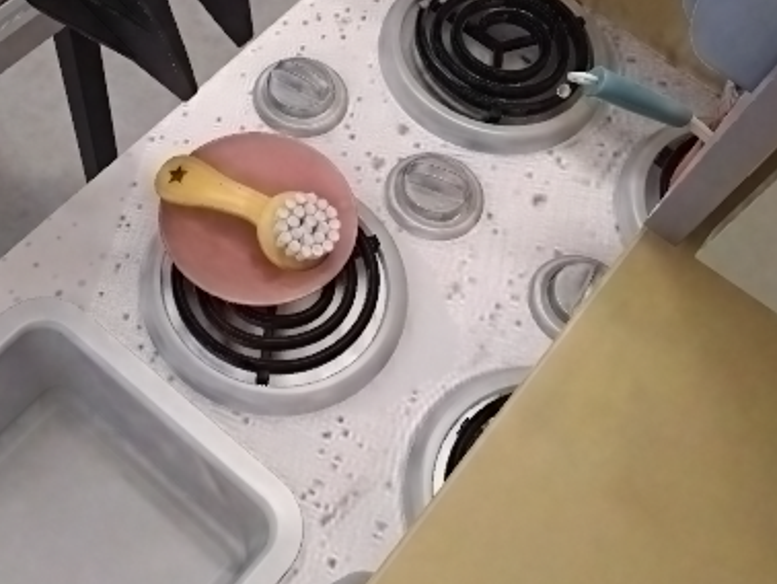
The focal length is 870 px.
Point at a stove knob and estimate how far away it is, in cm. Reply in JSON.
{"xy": [305, 77], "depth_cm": 47.9}
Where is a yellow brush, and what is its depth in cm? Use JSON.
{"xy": [305, 227], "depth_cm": 40.8}
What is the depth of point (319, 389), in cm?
41.3
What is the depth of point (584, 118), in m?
0.494
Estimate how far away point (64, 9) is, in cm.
34.5
